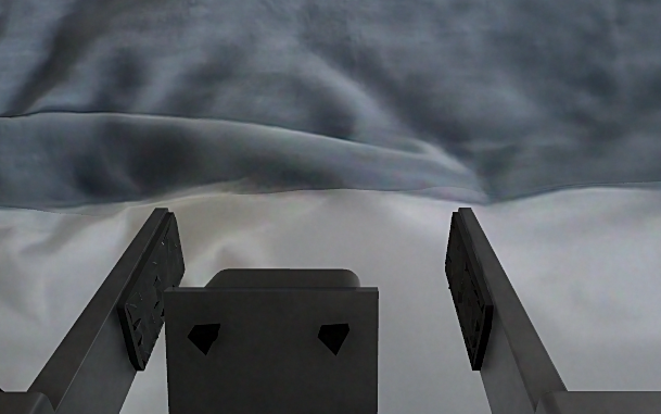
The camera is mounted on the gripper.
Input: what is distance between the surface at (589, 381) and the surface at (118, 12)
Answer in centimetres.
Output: 31.3 cm
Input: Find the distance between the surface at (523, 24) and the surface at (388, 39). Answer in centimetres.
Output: 7.9 cm
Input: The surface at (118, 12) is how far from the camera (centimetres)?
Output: 29.4 cm
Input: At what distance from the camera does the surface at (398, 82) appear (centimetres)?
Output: 27.8 cm
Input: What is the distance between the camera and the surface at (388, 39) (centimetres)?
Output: 28.7 cm
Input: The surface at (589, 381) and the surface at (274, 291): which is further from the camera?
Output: The surface at (589, 381)
